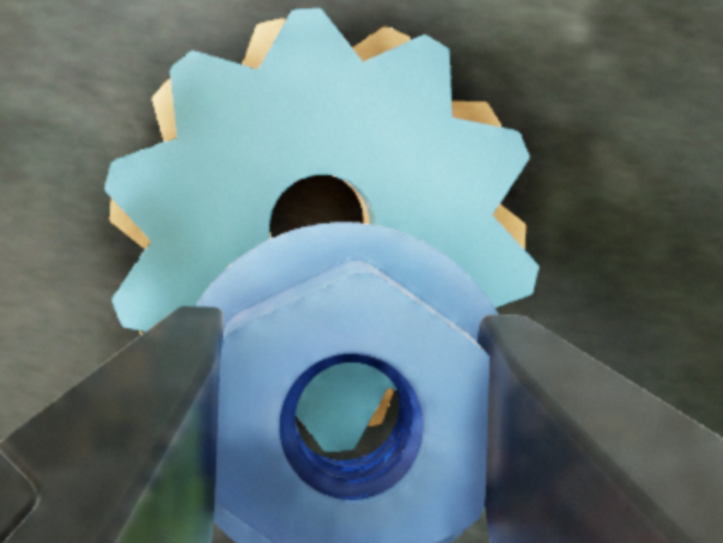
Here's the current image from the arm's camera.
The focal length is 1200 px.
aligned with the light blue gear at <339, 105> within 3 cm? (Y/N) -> Y
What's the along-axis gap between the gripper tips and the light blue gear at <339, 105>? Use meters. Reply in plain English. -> Counting only the direction the gripper points, the light blue gear at <339, 105> is ahead of the jaw tips by 0.040 m.
